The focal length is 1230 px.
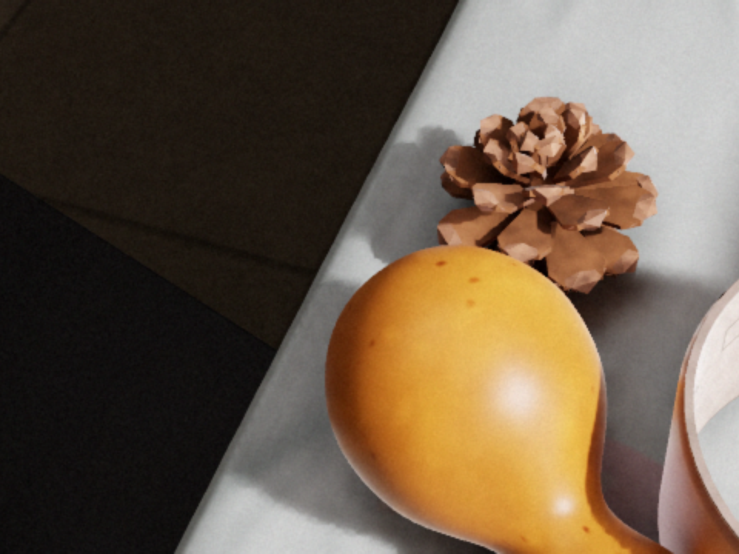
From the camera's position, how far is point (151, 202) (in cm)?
126.1

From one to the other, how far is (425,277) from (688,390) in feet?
0.165

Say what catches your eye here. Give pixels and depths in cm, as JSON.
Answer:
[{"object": "orange gourd", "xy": [482, 403], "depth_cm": 21.1}, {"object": "tape roll", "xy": [738, 339], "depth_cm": 23.4}, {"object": "brown pine cone", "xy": [516, 182], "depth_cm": 26.9}]

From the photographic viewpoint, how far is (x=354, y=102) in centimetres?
130.7

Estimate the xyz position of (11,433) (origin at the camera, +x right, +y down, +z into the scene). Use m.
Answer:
(-0.245, 0.107, 0.840)

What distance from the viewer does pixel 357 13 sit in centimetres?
138.5

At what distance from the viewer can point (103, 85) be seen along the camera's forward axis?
1.368 metres

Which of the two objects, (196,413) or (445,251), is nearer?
(445,251)

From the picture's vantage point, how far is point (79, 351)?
872mm

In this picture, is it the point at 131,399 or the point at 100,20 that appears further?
the point at 100,20

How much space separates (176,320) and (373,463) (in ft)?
2.195

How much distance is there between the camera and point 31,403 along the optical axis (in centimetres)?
85.1

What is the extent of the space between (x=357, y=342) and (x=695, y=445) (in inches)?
2.43

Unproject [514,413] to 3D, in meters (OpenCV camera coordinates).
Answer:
(0.025, 0.023, 0.211)

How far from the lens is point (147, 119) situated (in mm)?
1330

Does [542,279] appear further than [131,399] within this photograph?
No

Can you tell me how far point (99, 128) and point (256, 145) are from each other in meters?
0.181

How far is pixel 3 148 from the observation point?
133.1 cm
